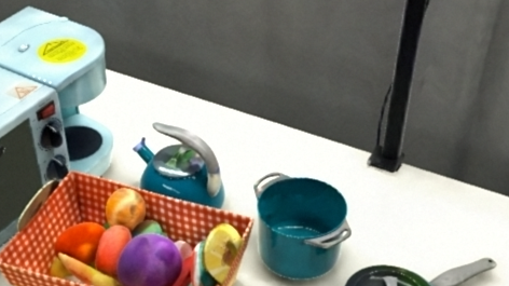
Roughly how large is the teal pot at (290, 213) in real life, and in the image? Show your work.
Real size ≈ 13.5 cm
Edges: (300, 177), (307, 279)
Size in the image = √((307 - 300)² + (279 - 177)²) = 102 px
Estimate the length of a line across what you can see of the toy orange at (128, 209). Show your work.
Real size ≈ 4.9 cm
Edges: (106, 205), (145, 213)
Size in the image = √((145 - 106)² + (213 - 205)²) = 40 px
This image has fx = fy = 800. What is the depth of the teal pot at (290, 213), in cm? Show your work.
Distance = focal length × real size / size in the image = 800 × 13.5 / 102 = 105.9 cm
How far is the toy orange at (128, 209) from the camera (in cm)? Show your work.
Distance = focal length × real size / size in the image = 800 × 4.9 / 40 = 98.0 cm
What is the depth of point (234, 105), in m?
1.949
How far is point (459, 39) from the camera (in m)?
1.535
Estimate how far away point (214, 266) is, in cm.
88.9
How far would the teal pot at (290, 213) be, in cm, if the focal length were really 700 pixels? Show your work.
Distance = focal length × real size / size in the image = 700 × 13.5 / 102 = 92.6 cm
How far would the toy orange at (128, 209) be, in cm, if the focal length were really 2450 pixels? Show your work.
Distance = focal length × real size / size in the image = 2450 × 4.9 / 40 = 300.1 cm
